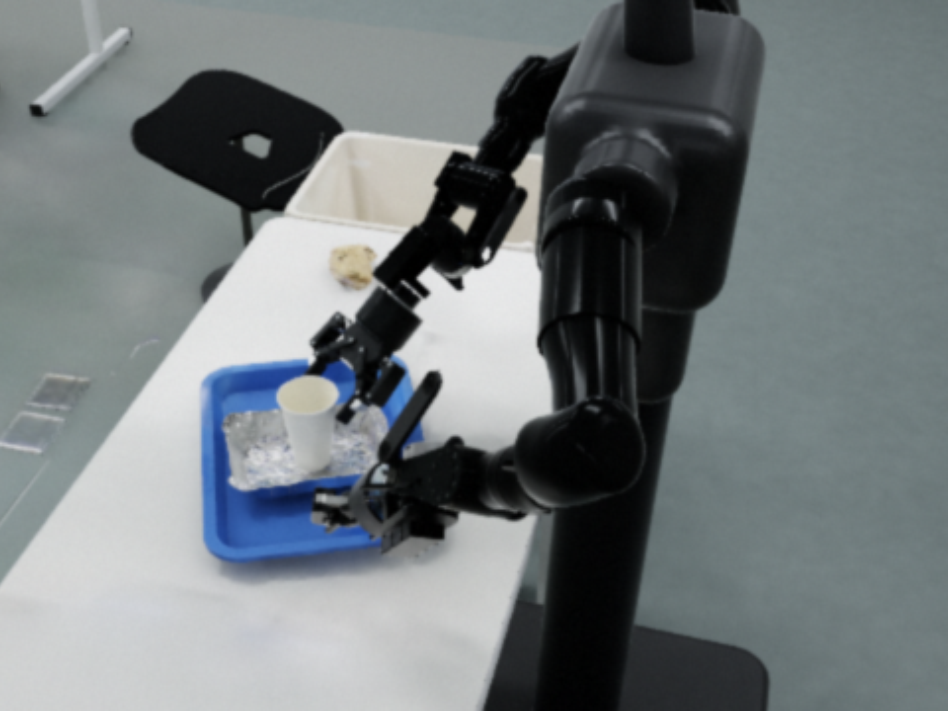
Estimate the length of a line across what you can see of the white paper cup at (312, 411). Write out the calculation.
True span ≈ 12.0 cm
Opposite edges: (302, 377), (327, 463)
Span in the image = sqrt((327 - 302)^2 + (463 - 377)^2) = 90 px
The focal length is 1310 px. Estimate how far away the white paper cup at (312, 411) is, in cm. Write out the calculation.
Distance = focal length * true span / span in the image = 1310 * 12.0 / 90 = 174.7 cm
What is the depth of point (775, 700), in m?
2.36
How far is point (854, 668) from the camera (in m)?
2.42
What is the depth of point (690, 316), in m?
1.41
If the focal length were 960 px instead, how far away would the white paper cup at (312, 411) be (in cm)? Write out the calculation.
Distance = focal length * true span / span in the image = 960 * 12.0 / 90 = 128.0 cm
